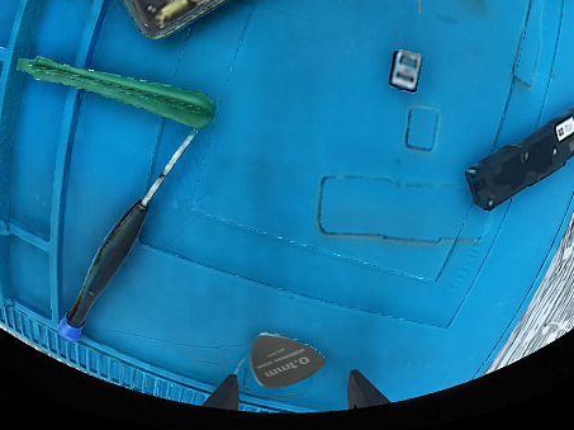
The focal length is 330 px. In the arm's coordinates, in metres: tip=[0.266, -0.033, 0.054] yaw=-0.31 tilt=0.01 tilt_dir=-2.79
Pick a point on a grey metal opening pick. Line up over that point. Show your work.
Grey metal opening pick: at (299, 358)
Spot straight below the gripper: (292, 363)
Offset right in the image ≈ 0.003 m
Offset up in the image ≈ 0.003 m
Image right, in the arm's axes = (cos(yaw), sin(yaw)) = (cos(-0.31), sin(-0.31)) = (0.952, -0.305)
Image up, in the arm's axes = (-sin(yaw), cos(yaw)) = (0.305, 0.952)
Move = offset right * image right + offset up * image up = 0.003 * (0.952, -0.305) + 0.003 * (0.305, 0.952) = (0.004, 0.002) m
Target = tip + move = (0.266, -0.033) + (0.004, 0.002) = (0.270, -0.031) m
Length of the move = sqrt(0.004^2 + 0.002^2) = 0.004 m
Lined up already (within 0.02 m)? 0.004 < 0.02, so yes
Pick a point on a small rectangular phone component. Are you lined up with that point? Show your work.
Small rectangular phone component: at (404, 69)
Spot straight below the gripper: (292, 363)
Offset right in the image ≈ 0.038 m
Offset up in the image ≈ 0.120 m
Image right, in the arm's axes = (cos(yaw), sin(yaw)) = (cos(-0.31), sin(-0.31)) = (0.952, -0.305)
Image up, in the arm's axes = (-sin(yaw), cos(yaw)) = (0.305, 0.952)
Move = offset right * image right + offset up * image up = 0.038 * (0.952, -0.305) + 0.120 * (0.305, 0.952) = (0.073, 0.103) m
Target = tip + move = (0.266, -0.033) + (0.073, 0.103) = (0.339, 0.070) m
Length of the move = sqrt(0.073^2 + 0.103^2) = 0.126 m
Lined up (within 0.02 m)? 0.126 >= 0.02, so no
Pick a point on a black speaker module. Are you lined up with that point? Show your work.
Black speaker module: at (520, 170)
Spot straight below the gripper: (292, 363)
Offset right in the image ≈ 0.089 m
Offset up in the image ≈ 0.087 m
Image right, in the arm's axes = (cos(yaw), sin(yaw)) = (cos(-0.31), sin(-0.31)) = (0.952, -0.305)
Image up, in the arm's axes = (-sin(yaw), cos(yaw)) = (0.305, 0.952)
Move = offset right * image right + offset up * image up = 0.089 * (0.952, -0.305) + 0.087 * (0.305, 0.952) = (0.111, 0.056) m
Target = tip + move = (0.266, -0.033) + (0.111, 0.056) = (0.377, 0.023) m
Length of the move = sqrt(0.111^2 + 0.056^2) = 0.124 m
Lined up (within 0.02 m)? 0.124 >= 0.02, so no
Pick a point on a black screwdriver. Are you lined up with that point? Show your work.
Black screwdriver: at (126, 231)
Spot straight below the gripper: (292, 363)
Offset right in the image ≈ -0.061 m
Offset up in the image ≈ 0.065 m
Image right, in the arm's axes = (cos(yaw), sin(yaw)) = (cos(-0.31), sin(-0.31)) = (0.952, -0.305)
Image up, in the arm's axes = (-sin(yaw), cos(yaw)) = (0.305, 0.952)
Move = offset right * image right + offset up * image up = -0.061 * (0.952, -0.305) + 0.065 * (0.305, 0.952) = (-0.038, 0.080) m
Target = tip + move = (0.266, -0.033) + (-0.038, 0.080) = (0.228, 0.047) m
Length of the move = sqrt((-0.038)^2 + 0.080^2) = 0.089 m
Lined up (within 0.02 m)? 0.089 >= 0.02, so no
